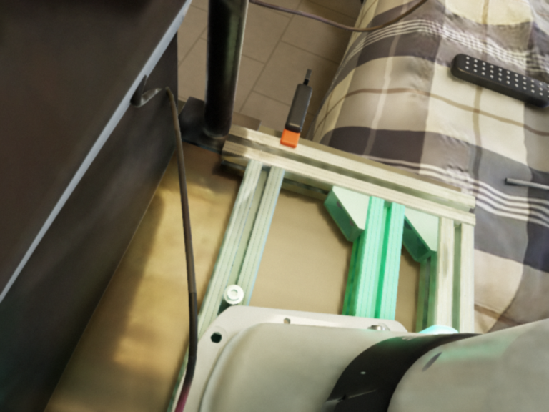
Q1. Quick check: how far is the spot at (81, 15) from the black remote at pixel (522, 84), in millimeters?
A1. 664 millimetres.

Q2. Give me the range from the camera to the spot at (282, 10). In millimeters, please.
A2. 405 millimetres.

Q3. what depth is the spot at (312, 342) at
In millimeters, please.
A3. 240 millimetres.

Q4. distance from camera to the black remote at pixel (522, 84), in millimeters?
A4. 639 millimetres.

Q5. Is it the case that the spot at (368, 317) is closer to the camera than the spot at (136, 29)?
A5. No.

